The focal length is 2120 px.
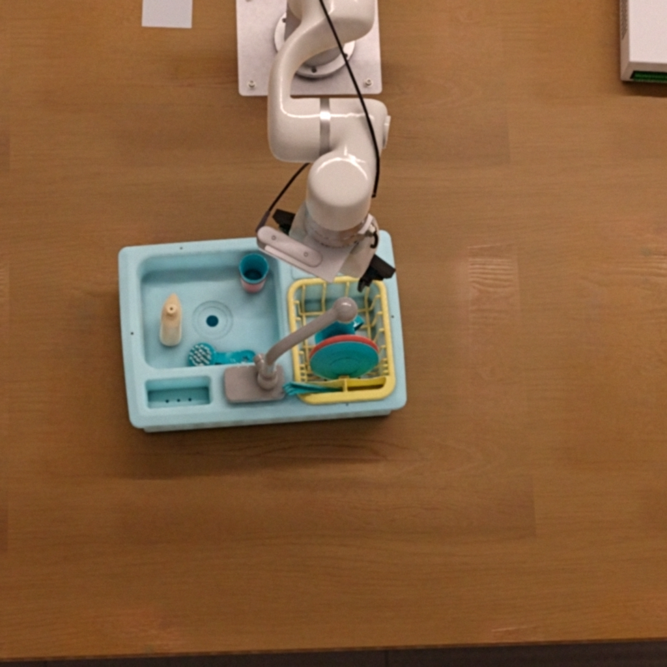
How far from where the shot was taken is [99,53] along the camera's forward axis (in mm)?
3251

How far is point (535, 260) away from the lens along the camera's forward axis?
3.192m

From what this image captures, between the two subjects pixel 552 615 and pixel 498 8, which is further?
pixel 498 8

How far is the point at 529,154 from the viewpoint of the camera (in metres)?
3.243

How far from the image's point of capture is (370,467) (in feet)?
10.115

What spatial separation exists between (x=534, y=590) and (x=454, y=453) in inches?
9.07

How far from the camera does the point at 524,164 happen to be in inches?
127.46

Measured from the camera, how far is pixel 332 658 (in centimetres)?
373.8

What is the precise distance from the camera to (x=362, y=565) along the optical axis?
3040 millimetres

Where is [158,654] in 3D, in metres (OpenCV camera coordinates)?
(-0.248, 0.455, 2.998)

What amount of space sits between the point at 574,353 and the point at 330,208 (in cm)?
77.7

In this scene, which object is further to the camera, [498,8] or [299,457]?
[498,8]

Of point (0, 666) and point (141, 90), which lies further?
point (0, 666)

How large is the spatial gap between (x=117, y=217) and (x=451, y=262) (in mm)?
506

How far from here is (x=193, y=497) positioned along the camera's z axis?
120.26 inches

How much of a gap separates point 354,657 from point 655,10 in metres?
1.264

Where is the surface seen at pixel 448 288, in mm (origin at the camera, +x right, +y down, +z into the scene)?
(172, -67, 3171)
